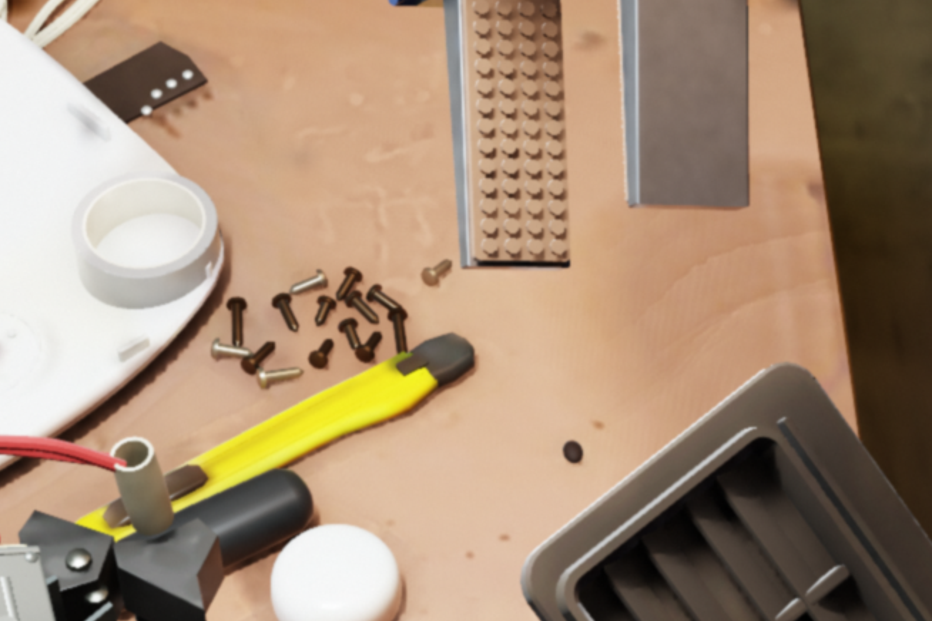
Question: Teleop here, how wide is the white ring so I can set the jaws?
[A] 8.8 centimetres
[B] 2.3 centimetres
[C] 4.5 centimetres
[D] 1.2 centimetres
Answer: [C]

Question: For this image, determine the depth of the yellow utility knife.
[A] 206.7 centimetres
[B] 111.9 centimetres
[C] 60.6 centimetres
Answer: [B]

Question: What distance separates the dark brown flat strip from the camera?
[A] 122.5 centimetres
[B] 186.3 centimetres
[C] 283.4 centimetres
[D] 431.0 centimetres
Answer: [A]

